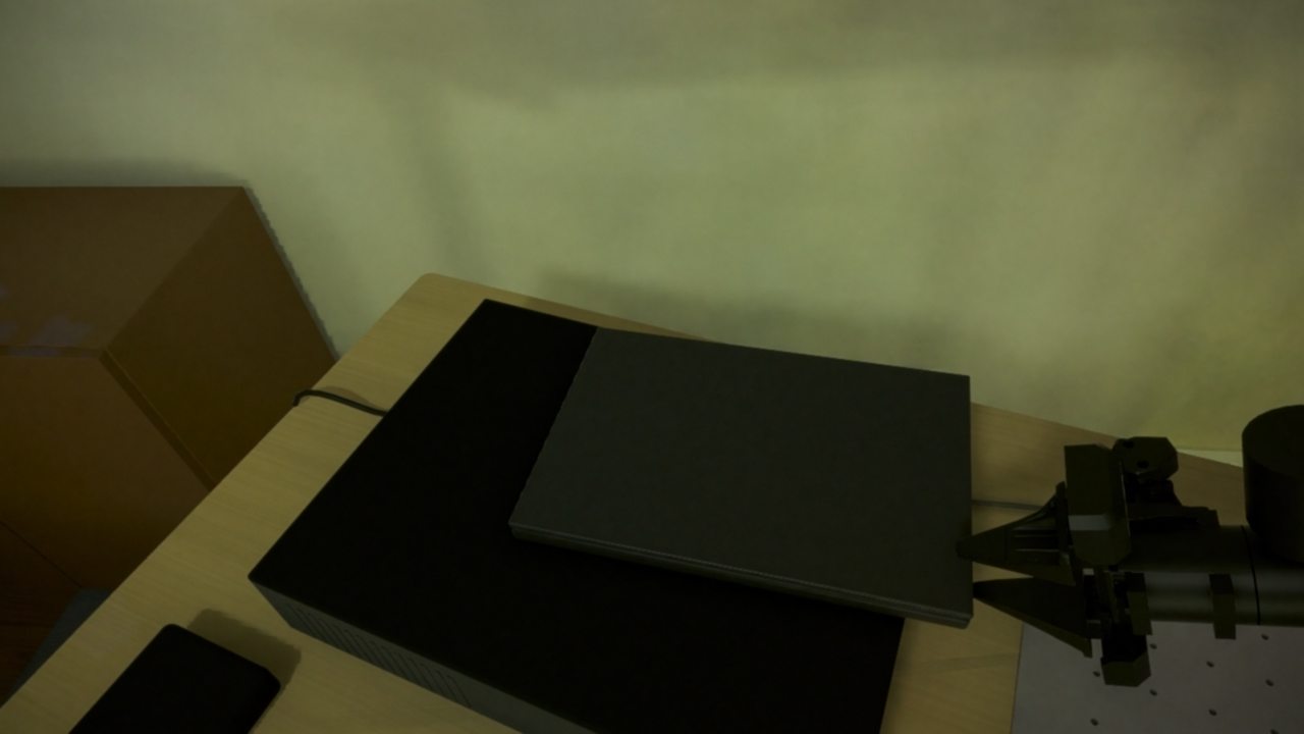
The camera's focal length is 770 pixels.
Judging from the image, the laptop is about 33.8 centimeters long.
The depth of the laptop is 58.7 centimeters.
